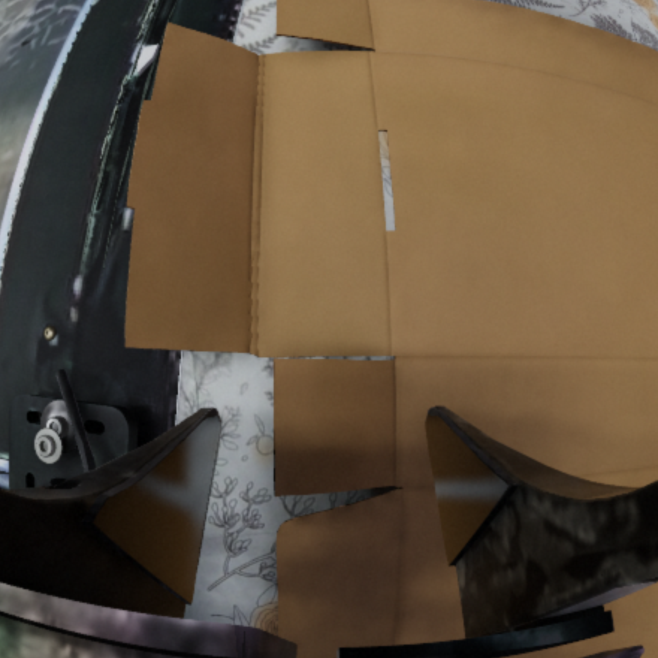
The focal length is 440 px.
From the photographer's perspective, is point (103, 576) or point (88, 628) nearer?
point (88, 628)

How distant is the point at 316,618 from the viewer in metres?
0.170

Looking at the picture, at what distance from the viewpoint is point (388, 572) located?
179mm

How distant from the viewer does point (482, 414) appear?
0.631ft

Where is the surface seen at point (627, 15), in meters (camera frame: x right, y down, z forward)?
(0.254, -0.273, 0.244)

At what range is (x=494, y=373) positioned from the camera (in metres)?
0.196

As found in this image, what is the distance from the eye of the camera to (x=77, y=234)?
207mm

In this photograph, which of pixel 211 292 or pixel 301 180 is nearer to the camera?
pixel 211 292

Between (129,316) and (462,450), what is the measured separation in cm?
13.3

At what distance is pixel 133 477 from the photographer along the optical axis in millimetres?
86

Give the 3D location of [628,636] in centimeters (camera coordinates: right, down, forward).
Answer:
(18.7, 17.5, 17.2)

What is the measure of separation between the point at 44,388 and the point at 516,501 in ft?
0.722

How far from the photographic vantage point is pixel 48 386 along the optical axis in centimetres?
19.3

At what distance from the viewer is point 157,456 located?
9.9 cm

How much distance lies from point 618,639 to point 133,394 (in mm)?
310

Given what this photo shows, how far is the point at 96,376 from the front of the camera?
19.6 cm

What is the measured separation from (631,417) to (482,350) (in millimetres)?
97

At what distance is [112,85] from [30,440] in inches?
8.44

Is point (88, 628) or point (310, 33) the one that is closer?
point (88, 628)

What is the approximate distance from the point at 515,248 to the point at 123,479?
199 mm

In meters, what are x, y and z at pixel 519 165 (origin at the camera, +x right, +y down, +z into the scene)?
(0.104, -0.091, 0.214)

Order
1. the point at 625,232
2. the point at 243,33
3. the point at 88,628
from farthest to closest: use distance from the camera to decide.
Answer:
the point at 243,33, the point at 625,232, the point at 88,628

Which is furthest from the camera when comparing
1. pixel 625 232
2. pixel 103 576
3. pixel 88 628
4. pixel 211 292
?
pixel 625 232
